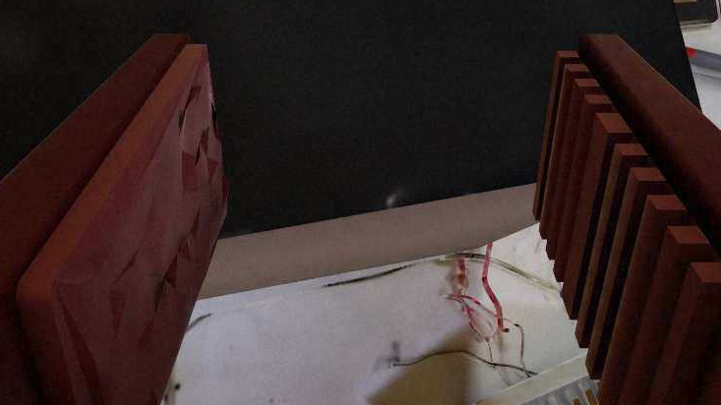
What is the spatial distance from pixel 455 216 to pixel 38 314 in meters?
0.145

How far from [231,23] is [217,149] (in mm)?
71

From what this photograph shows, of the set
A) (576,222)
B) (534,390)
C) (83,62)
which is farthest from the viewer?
(534,390)

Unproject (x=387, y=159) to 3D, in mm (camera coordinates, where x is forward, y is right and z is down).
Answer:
(140, 5, -8)

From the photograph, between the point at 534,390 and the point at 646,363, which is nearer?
the point at 646,363

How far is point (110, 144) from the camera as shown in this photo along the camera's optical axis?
0.054m

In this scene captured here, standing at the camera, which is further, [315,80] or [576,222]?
[315,80]

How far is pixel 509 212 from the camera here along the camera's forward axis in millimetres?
196

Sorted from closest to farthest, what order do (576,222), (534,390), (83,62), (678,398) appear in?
1. (678,398)
2. (576,222)
3. (83,62)
4. (534,390)

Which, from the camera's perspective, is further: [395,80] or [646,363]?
[395,80]

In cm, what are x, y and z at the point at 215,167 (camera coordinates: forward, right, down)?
(7.6, -1.6, -0.4)

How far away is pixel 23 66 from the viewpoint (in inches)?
5.48

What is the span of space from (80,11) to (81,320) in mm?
115

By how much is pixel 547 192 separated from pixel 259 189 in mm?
73

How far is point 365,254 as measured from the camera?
0.836ft

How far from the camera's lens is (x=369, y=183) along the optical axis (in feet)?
0.455

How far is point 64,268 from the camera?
0.041 m

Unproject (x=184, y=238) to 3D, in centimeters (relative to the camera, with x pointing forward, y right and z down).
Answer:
(6.6, -1.7, 0.3)

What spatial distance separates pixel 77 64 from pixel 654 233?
123 mm

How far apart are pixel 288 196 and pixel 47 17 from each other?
0.196 ft

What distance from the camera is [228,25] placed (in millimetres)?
142

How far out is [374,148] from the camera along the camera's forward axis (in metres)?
0.140

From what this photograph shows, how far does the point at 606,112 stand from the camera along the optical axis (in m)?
0.063
